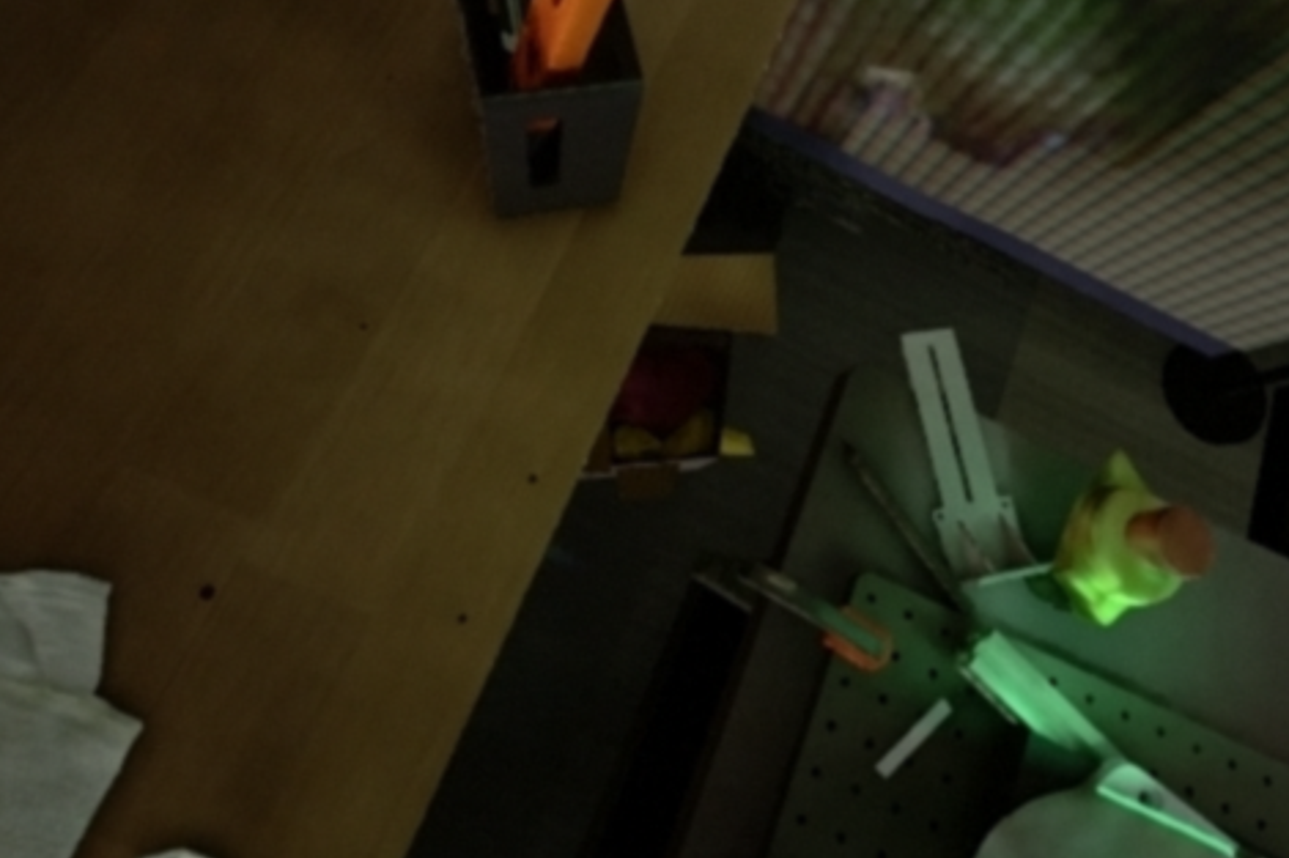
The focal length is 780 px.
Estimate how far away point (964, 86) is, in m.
1.130
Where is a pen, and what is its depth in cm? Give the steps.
Location: (884, 500)
Edge pixels: (842, 440), (971, 613)
Size in the image = √((971 - 842)² + (613 - 440)²) = 216 px
Actual size ≈ 13.2 cm
Distance from the camera = focal length · actual size / size in the image = 780 · 13.2 / 216 = 47.7 cm
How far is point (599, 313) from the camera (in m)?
0.482
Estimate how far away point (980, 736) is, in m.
0.469
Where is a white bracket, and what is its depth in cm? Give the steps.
Location: (977, 527)
Edge pixels: (901, 334), (1006, 579)
Size in the image = √((1006 - 901)² + (579 - 334)²) = 267 px
Actual size ≈ 17.4 cm
Distance from the camera = focal length · actual size / size in the image = 780 · 17.4 / 267 = 50.8 cm
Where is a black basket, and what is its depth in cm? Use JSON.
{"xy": [588, 160], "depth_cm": 43.8}
